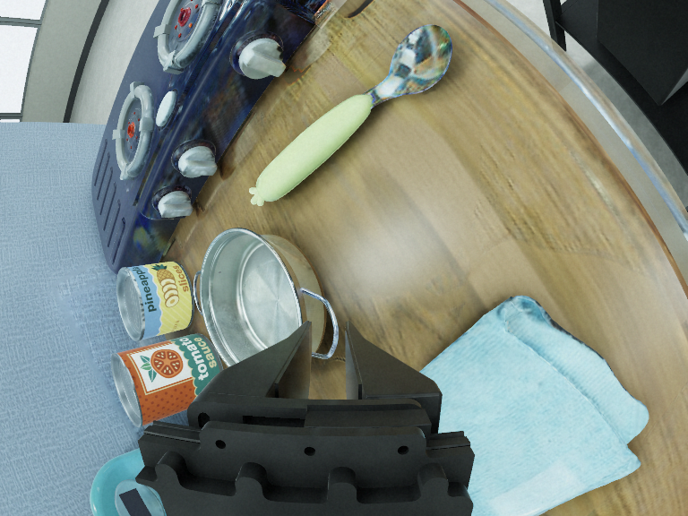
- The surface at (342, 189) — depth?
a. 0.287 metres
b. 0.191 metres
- b
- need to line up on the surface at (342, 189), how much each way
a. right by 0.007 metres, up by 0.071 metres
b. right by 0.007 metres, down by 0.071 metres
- a
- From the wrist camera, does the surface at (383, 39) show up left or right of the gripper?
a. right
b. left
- a
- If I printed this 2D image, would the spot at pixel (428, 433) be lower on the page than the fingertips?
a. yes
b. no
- a
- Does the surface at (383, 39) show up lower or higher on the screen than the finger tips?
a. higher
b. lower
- a
